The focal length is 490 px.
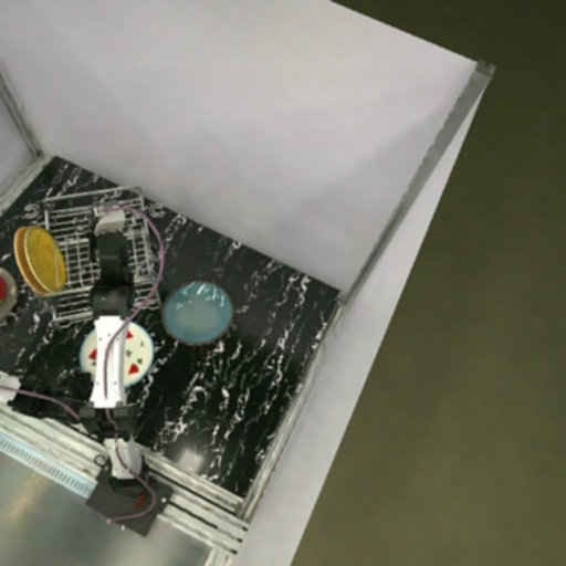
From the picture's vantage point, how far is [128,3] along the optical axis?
3.381 feet

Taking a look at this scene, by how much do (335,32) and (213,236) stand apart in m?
0.902

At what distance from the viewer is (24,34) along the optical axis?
1.270 meters

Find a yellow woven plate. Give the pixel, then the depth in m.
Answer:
(40, 251), 1.288 m

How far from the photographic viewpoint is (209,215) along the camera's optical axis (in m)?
1.623

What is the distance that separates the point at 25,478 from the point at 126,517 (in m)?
0.293

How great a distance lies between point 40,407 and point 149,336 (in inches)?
14.64

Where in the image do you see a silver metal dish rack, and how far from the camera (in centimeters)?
[52,308], 140.8 centimeters

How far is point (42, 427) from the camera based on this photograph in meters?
1.356

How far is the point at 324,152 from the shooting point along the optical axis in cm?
113.7

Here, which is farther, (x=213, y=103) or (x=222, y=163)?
(x=222, y=163)

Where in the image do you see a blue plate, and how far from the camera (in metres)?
(189, 305), 1.520 metres

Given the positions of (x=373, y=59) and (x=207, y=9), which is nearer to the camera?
(x=373, y=59)

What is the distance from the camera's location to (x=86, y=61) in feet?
4.094

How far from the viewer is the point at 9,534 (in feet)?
4.073

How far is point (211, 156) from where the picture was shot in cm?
134.7

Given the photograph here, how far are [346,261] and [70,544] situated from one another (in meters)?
1.060

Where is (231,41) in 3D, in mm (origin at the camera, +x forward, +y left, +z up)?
(992, 104, 488)

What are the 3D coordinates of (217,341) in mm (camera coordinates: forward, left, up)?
(1512, 202, -179)
